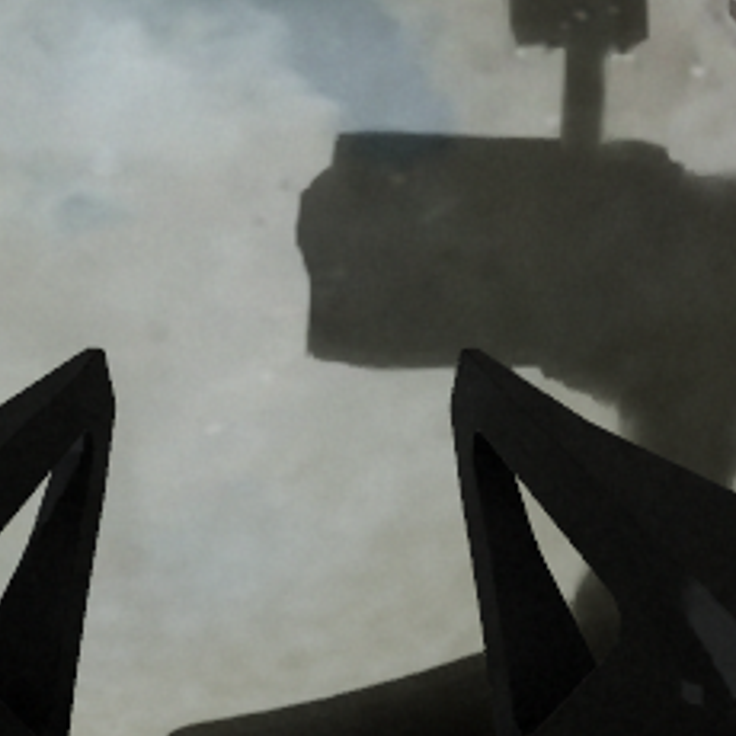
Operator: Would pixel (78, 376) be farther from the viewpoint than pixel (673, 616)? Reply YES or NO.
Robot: YES.
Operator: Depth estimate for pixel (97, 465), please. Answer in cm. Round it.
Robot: Roughly 10 centimeters.
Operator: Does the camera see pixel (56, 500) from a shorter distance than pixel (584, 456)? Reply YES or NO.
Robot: NO.
